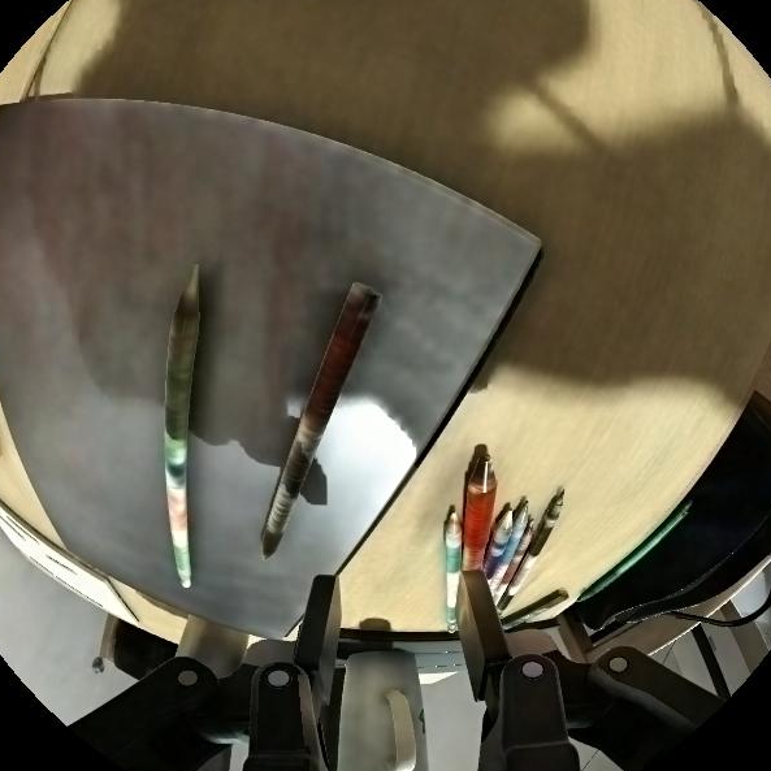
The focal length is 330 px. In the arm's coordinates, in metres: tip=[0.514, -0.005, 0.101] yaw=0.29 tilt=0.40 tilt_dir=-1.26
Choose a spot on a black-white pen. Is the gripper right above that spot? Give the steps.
Black-white pen: at (514, 588)
Where the gripper would land: (394, 500)
Gap right in the picture ≈ 0.090 m
Gap up in the picture ≈ -0.125 m
Picture right, in the arm's axes = (cos(yaw), sin(yaw)) = (cos(0.29), sin(0.29)) = (0.958, 0.286)
Picture up, in the arm's axes = (-sin(yaw), cos(yaw)) = (-0.286, 0.958)
Move = gap right · picture right + gap up · picture up = 0.090 · (0.958, 0.286) + (-0.125) · (-0.286, 0.958) = (0.122, -0.094) m
New position = tip + move = (0.514, -0.005) + (0.122, -0.094) = (0.636, -0.099) m
Length of the move = √(0.122² + (-0.094)²) = 0.154 m
Lined up (within 0.02 m)? 0.154 ≥ 0.02, so no
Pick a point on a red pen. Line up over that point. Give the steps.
Red pen: at (485, 486)
Where the gripper would land: (394, 500)
Gap right in the picture ≈ 0.039 m
Gap up in the picture ≈ 0.002 m
Picture right, in the arm's axes = (cos(yaw), sin(yaw)) = (cos(0.29), sin(0.29)) = (0.958, 0.286)
Picture up, in the arm's axes = (-sin(yaw), cos(yaw)) = (-0.286, 0.958)
Move = gap right · picture right + gap up · picture up = 0.039 · (0.958, 0.286) + 0.002 · (-0.286, 0.958) = (0.037, 0.013) m
New position = tip + move = (0.514, -0.005) + (0.037, 0.013) = (0.551, 0.008) m
Length of the move = √(0.037² + 0.013²) = 0.039 m
Lined up to begin with (within 0.02 m)? 0.039 ≥ 0.02, so no
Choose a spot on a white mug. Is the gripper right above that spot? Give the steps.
White mug: at (378, 705)
Where the gripper would land: (394, 500)
Gap right in the picture ≈ -0.010 m
Gap up in the picture ≈ -0.251 m
Picture right, in the arm's axes = (cos(yaw), sin(yaw)) = (cos(0.29), sin(0.29)) = (0.958, 0.286)
Picture up, in the arm's axes = (-sin(yaw), cos(yaw)) = (-0.286, 0.958)
Move = gap right · picture right + gap up · picture up = -0.010 · (0.958, 0.286) + (-0.251) · (-0.286, 0.958) = (0.062, -0.243) m
New position = tip + move = (0.514, -0.005) + (0.062, -0.243) = (0.576, -0.248) m
Length of the move = √(0.062² + (-0.243)²) = 0.251 m
Lined up (within 0.02 m)? 0.251 ≥ 0.02, so no
